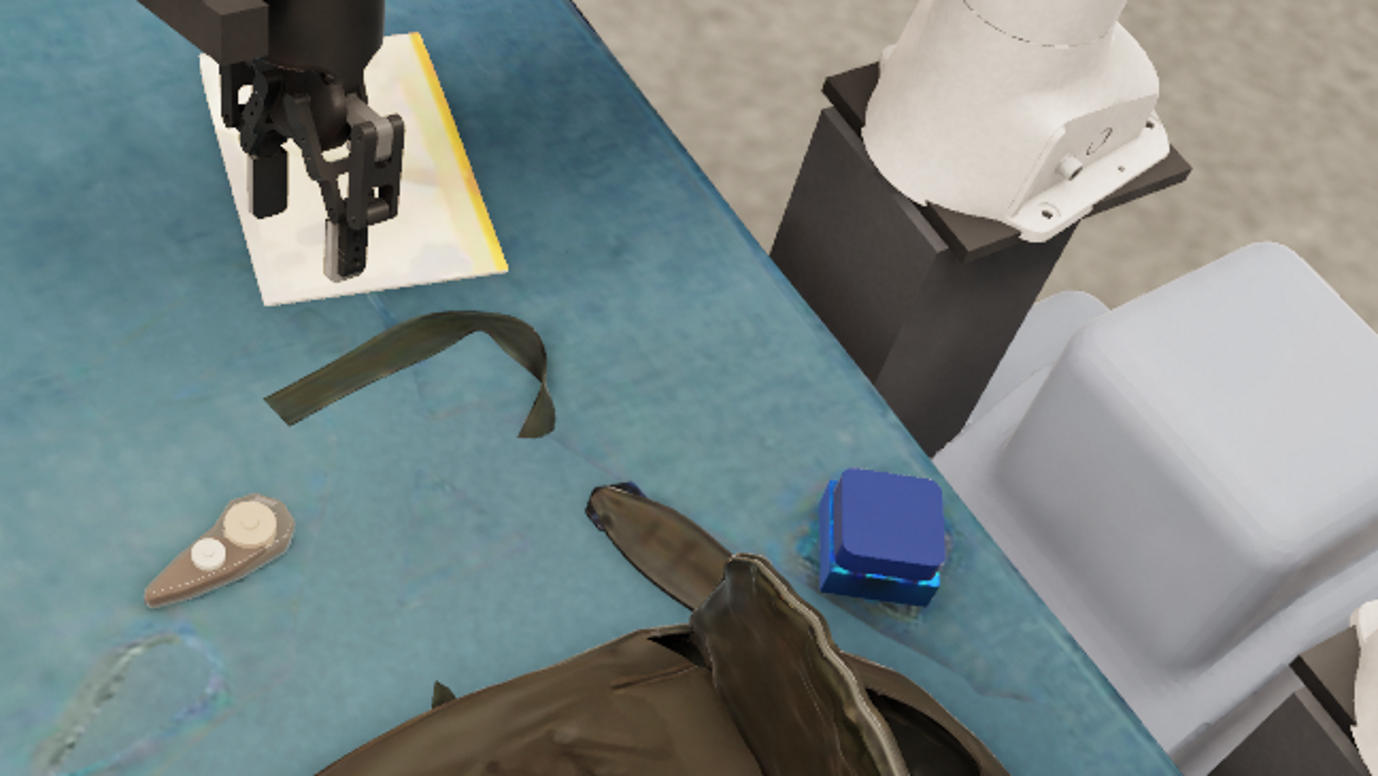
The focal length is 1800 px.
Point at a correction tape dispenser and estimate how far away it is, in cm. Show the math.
Location: (254, 526)
Edge pixels: (144, 595), (287, 509)
Apparent span = √((287 − 144)² + (595 − 509)²) = 167 px
Physical span ≈ 9.0 cm
Distance = focal length × physical span ÷ apparent span = 1800 × 9.0 ÷ 167 = 97.0 cm
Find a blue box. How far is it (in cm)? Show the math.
Location: (900, 513)
Edge pixels: (872, 599), (890, 472)
Apparent span = √((890 − 872)² + (599 − 472)²) = 128 px
Physical span ≈ 7.3 cm
Distance = focal length × physical span ÷ apparent span = 1800 × 7.3 ÷ 128 = 102.7 cm
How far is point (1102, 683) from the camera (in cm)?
102.2
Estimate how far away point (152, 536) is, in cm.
97.4
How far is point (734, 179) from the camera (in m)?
2.282
